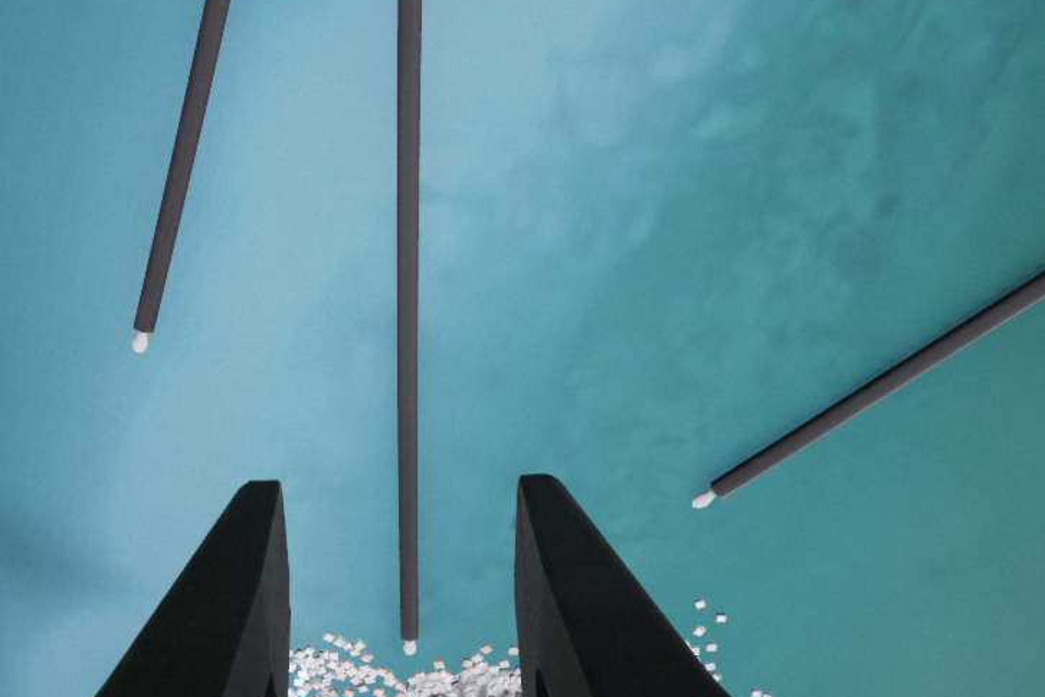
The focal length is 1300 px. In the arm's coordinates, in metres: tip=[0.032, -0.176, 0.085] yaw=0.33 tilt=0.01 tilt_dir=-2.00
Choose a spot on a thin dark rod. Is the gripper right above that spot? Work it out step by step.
Thin dark rod: pixel (406, 234)
Going straight down, the gripper lands at: (398, 348)
Gap right in the image: about 0.002 m
Gap up in the image: about 0.014 m
Image right, in the arm's axes = (cos(yaw), sin(yaw)) = (cos(0.33), sin(0.33)) = (0.946, 0.324)
Image up, in the arm's axes = (-sin(yaw), cos(yaw)) = (-0.324, 0.946)
Move = gap right * image right + gap up * image up = 0.002 * (0.946, 0.324) + 0.014 * (-0.324, 0.946) = (-0.003, 0.014) m
New position = tip + move = (0.032, -0.176) + (-0.003, 0.014) = (0.029, -0.162) m
Distance to move = sqrt((-0.003)^2 + 0.014^2) = 0.014 m
Lined up (within 0.02 m)? 0.014 < 0.02, so yes
